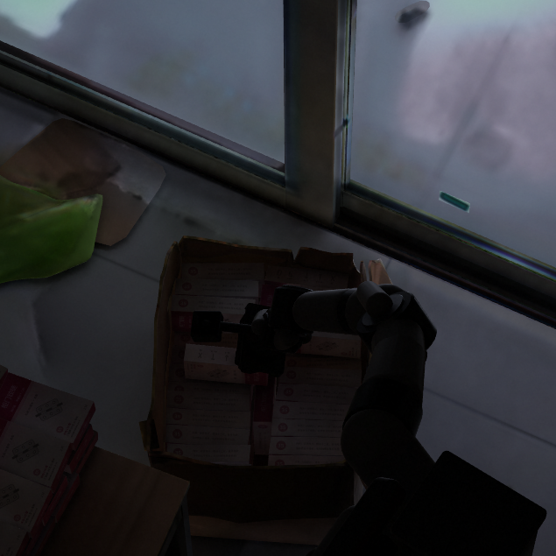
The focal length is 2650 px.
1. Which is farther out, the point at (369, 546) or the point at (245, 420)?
the point at (245, 420)
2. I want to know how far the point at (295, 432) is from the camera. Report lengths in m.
approximately 3.9m
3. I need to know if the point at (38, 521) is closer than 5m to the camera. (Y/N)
Y
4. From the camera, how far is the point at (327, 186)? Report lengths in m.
approximately 4.2m
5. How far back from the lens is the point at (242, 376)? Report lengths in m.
approximately 3.9m
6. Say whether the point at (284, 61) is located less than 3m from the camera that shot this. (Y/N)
N
